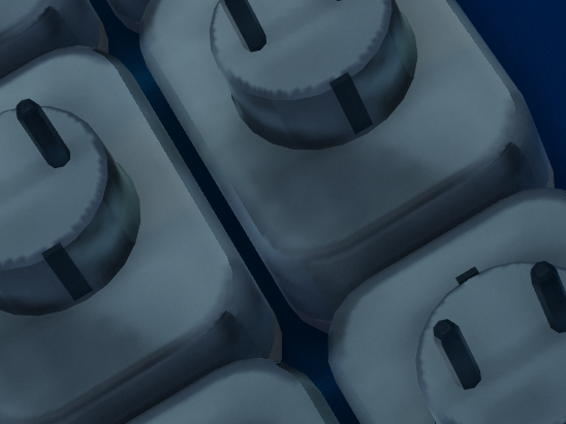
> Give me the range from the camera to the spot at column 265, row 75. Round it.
53 centimeters.
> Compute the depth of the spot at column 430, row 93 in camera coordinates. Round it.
54 centimeters.
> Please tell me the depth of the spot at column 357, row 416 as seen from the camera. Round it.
52 centimeters.
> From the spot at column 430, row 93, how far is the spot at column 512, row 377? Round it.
8 centimeters.
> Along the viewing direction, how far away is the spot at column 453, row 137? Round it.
54 centimeters.
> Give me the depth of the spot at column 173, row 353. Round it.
53 centimeters.
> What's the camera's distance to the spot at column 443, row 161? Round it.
53 centimeters.
